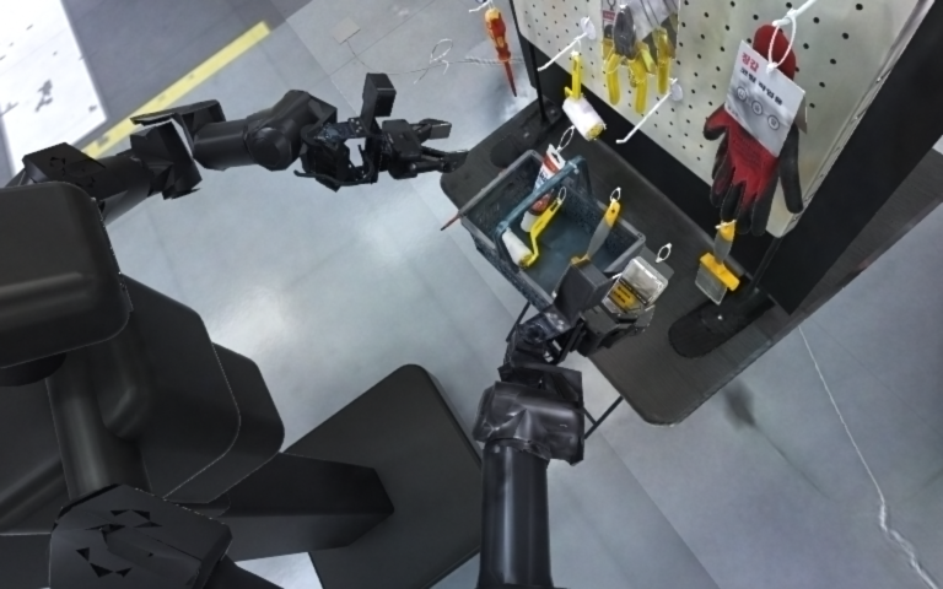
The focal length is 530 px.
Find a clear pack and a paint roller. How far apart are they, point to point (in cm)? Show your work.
Clear pack: at (646, 288), depth ~ 75.3 cm
Paint roller: at (577, 115), depth ~ 91.9 cm
Difference in the image plane ~ 31.0 cm
Depth difference = 91.9 - 75.3 = 16.6 cm
Total distance = sqrt(difference in the image plane**2 + depth difference**2) = sqrt(31.0**2 + 16.6**2) = 35.2 cm
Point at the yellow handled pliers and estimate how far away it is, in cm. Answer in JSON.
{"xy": [626, 20], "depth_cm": 52.7}
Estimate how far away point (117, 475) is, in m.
0.47
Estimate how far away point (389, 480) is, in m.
1.53
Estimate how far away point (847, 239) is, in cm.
67.4
